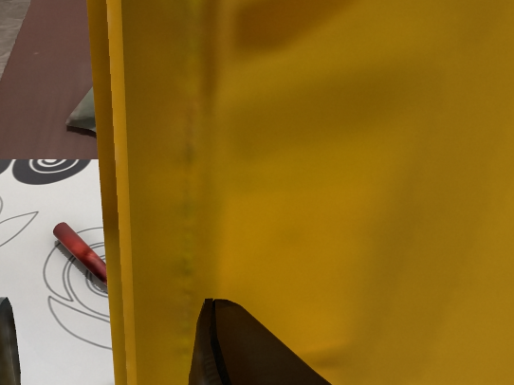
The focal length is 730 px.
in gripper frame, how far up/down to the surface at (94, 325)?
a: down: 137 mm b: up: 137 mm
a: down: 137 mm

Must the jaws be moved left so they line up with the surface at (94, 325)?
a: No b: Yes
b: Yes

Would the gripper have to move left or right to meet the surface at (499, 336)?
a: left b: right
b: right

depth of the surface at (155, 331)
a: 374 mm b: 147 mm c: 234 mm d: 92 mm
d: 92 mm

